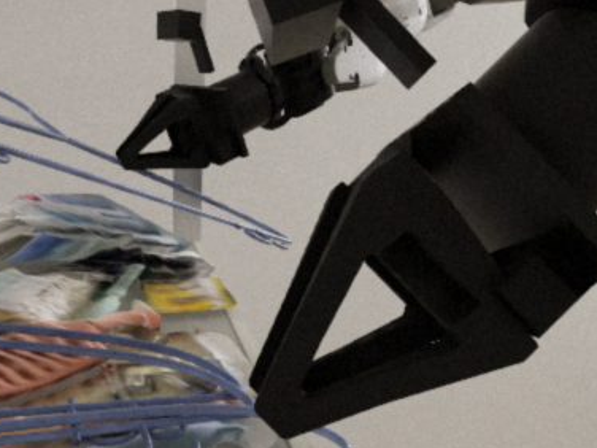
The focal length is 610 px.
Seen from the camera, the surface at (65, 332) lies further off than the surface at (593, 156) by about 209 mm.
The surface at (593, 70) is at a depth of 178 mm.
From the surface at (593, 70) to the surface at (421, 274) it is 75 mm.
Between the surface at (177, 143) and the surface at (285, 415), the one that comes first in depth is the surface at (285, 415).
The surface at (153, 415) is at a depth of 316 mm.
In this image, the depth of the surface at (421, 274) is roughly 177 mm.
